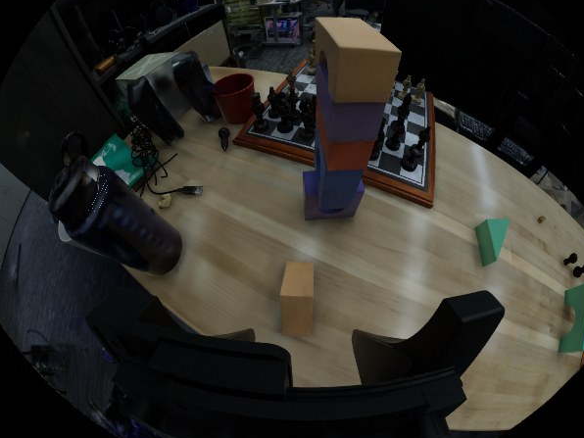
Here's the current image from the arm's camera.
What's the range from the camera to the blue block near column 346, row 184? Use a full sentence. The distance from the camera to the blue block near column 346, row 184 is 21.1 centimetres.
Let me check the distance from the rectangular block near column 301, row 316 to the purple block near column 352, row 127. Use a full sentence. In the real scene, the rectangular block near column 301, row 316 and the purple block near column 352, row 127 are separated by 21.1 centimetres, point to point.
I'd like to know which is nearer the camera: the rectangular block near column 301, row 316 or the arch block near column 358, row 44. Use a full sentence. Of the rectangular block near column 301, row 316 and the arch block near column 358, row 44, nearest the camera position is the arch block.
